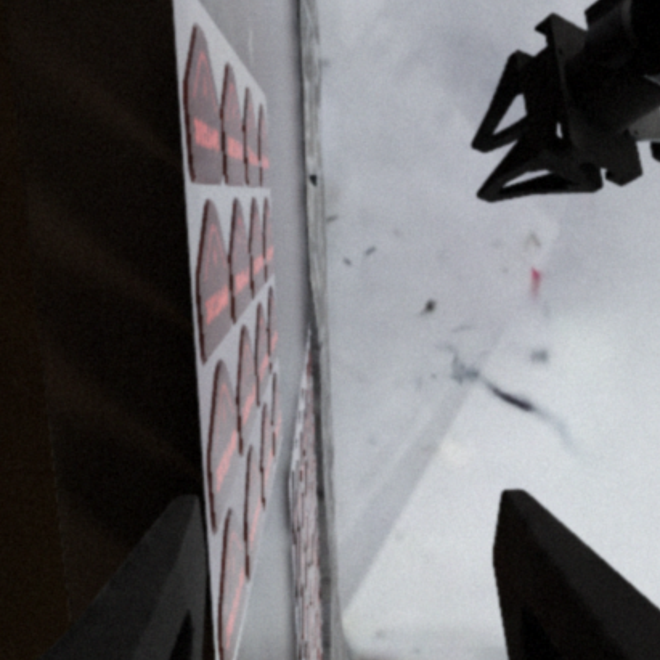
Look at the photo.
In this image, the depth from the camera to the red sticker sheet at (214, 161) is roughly 14.5 cm.
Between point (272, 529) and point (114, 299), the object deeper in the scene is point (272, 529).
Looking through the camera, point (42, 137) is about 13.9 cm away.
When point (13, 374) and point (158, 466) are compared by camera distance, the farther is point (13, 374).
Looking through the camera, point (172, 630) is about 8.8 cm away.
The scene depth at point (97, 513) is 15.3 cm.
